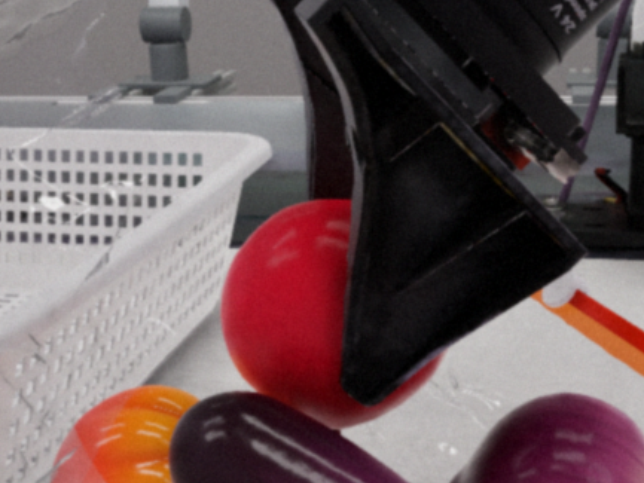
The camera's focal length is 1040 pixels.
Prompt: What is the depth value of pixel (113, 440)? [mm]
Response: 345

Prompt: At what distance from the camera does pixel (311, 185) appear? [mm]
Response: 366

Prompt: How far away does pixel (228, 397) sit from the point where this was shot? [mm]
Response: 294

